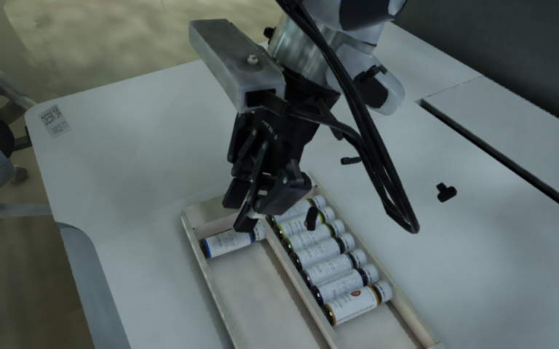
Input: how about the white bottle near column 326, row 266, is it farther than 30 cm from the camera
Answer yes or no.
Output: yes
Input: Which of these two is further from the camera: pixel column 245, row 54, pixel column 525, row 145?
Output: pixel column 525, row 145
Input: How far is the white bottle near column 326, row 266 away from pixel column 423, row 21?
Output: about 68.9 cm
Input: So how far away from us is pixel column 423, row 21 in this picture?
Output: about 97.9 cm
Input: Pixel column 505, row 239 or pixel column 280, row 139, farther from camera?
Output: pixel column 505, row 239
